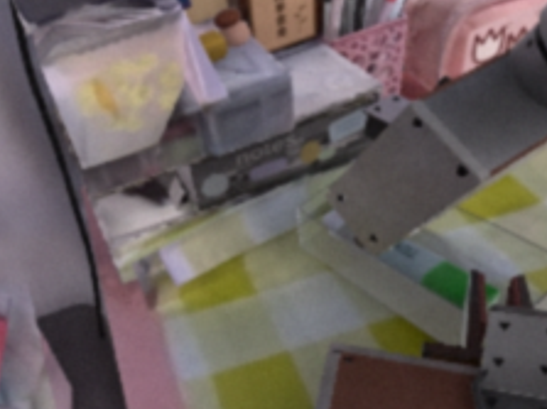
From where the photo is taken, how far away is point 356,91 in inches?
17.60

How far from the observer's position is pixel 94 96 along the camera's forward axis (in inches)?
12.28

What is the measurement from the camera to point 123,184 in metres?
0.384

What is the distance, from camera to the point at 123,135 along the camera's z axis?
0.331 metres

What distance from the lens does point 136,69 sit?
0.316m

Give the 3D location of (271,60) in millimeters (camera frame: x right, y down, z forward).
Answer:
(-8, -98, 404)

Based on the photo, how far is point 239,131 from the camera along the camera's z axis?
0.396m

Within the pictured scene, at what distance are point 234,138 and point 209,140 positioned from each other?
17mm

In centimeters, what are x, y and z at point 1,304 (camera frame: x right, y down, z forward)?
(-23.3, 8.6, 43.7)

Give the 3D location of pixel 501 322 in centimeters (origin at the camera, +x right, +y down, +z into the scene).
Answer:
(8.7, 5.0, 27.0)

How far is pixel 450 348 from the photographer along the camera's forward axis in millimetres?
300

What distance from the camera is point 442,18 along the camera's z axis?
54.0 centimetres

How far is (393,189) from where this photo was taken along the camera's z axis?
0.296 m
